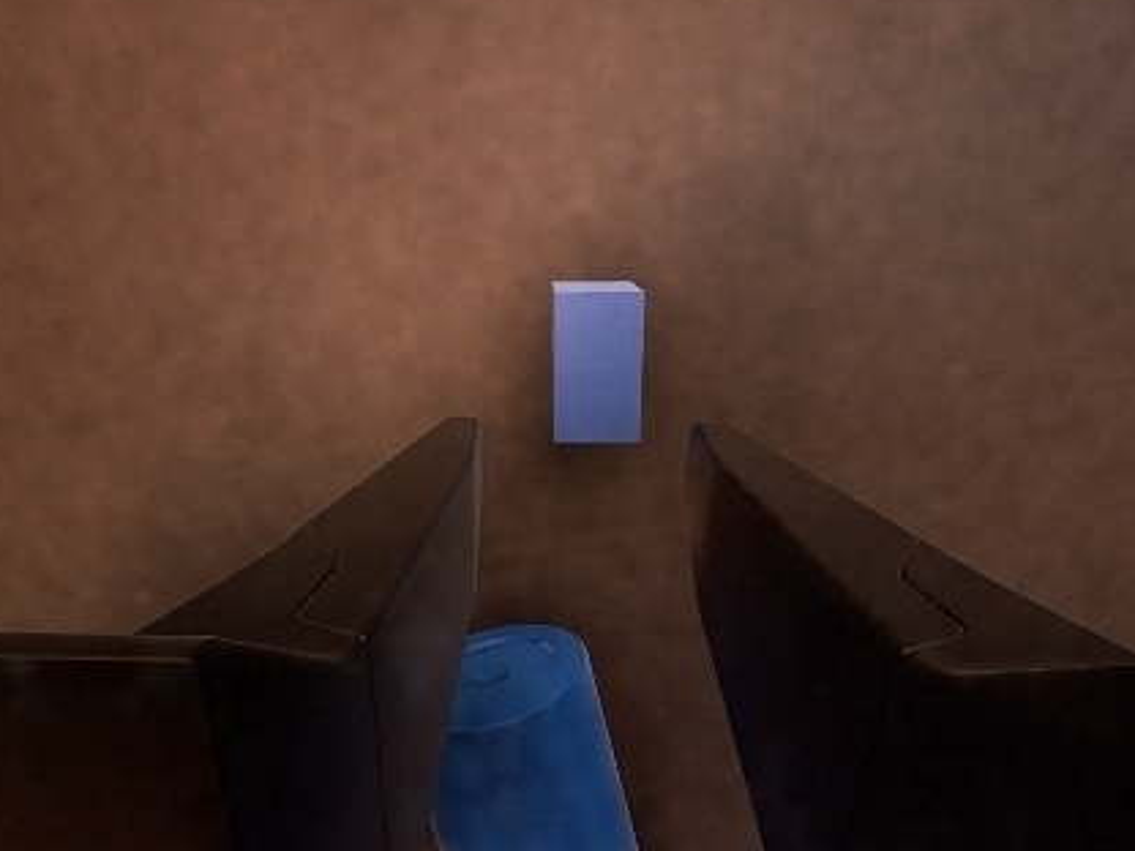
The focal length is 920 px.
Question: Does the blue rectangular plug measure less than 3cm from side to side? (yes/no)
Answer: yes

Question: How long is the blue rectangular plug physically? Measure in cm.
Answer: approximately 2.3cm

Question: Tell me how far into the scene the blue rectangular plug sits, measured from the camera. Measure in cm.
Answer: approximately 12.9cm

